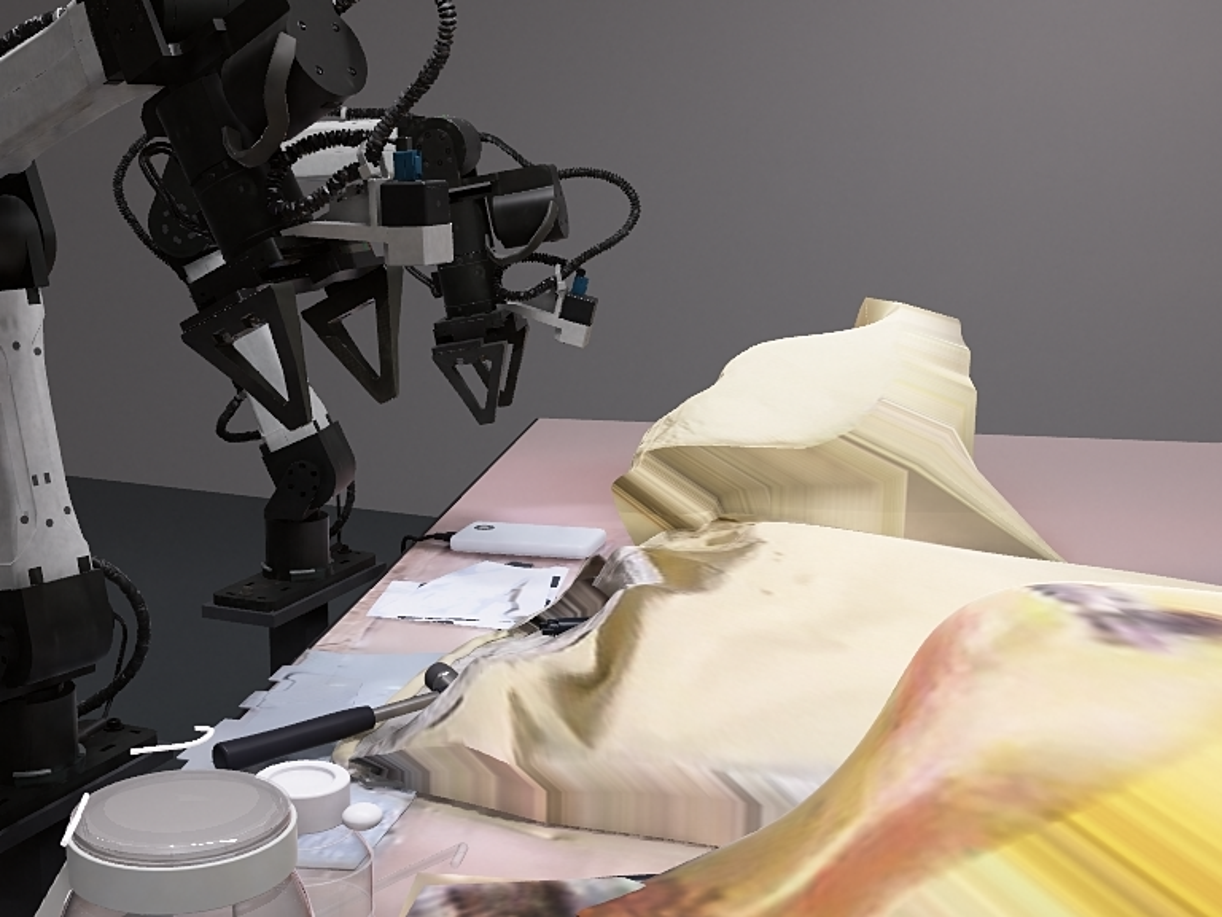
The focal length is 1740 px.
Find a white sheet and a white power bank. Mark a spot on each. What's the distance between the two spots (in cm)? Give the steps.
White sheet: at (519, 594), depth: about 166.8 cm
White power bank: at (506, 534), depth: about 186.0 cm
Gap across the image: about 5.5 cm
Depth gap = 186.0 - 166.8 = 19.2 cm
Total distance = sqrt(gap across the image^2 + depth gap^2) = sqrt(5.5^2 + 19.2^2) = 20.0 cm
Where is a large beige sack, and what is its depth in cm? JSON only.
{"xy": [914, 397], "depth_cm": 148.2}
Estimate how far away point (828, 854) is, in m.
0.57
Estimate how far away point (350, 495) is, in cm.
178.1
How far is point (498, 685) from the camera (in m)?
1.20
